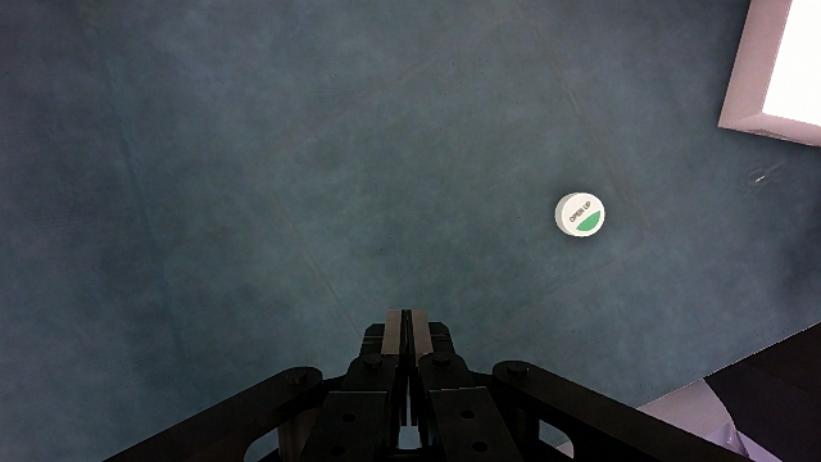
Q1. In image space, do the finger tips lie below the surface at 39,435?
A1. No.

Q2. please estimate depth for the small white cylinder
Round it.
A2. 30 centimetres.

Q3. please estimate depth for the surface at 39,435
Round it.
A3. 32 centimetres.

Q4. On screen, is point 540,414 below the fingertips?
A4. Yes.

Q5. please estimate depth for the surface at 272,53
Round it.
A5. 30 centimetres.

